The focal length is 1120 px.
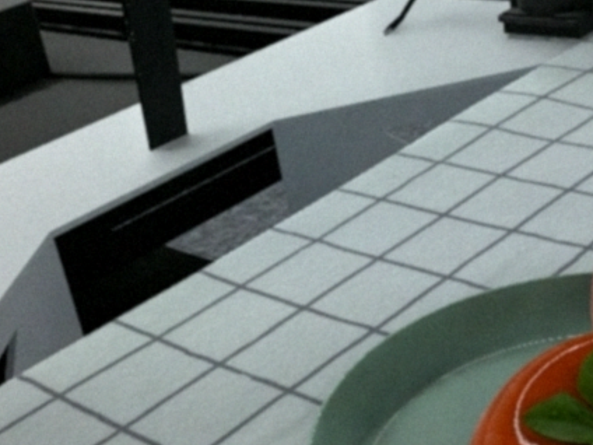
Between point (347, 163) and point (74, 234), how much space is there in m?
0.177

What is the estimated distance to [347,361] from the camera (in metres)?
0.426

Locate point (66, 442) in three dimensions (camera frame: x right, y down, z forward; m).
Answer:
(-0.083, 0.080, 0.414)

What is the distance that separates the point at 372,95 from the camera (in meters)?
0.715

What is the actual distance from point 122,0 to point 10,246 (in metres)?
0.156

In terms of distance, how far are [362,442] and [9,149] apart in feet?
1.802

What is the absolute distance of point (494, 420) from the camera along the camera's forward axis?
0.930ft

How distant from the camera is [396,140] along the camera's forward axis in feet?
2.367

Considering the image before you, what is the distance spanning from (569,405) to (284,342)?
185 mm

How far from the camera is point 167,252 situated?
3.513ft

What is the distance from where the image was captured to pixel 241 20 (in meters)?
0.982

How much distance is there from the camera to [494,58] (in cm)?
74.1

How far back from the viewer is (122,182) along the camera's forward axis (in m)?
0.655

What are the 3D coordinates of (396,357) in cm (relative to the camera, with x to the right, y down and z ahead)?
(3.5, 4.8, 39.5)

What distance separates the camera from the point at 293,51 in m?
0.838

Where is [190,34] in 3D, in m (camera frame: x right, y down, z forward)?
(-0.094, -0.169, 1.017)
